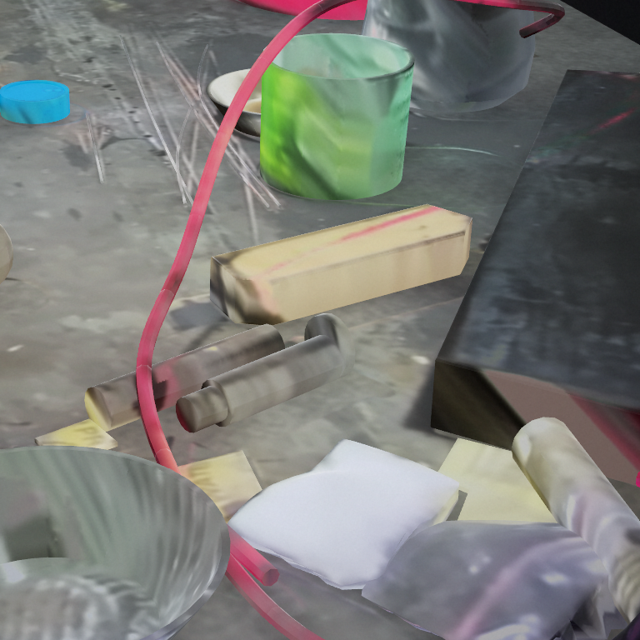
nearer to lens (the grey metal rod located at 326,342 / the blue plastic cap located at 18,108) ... grey metal rod
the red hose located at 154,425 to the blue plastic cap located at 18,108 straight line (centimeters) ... 28.8
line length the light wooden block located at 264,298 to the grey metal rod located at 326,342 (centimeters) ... 4.3
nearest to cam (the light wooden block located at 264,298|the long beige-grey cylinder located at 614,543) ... long beige-grey cylinder
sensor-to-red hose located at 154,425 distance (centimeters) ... 45.4
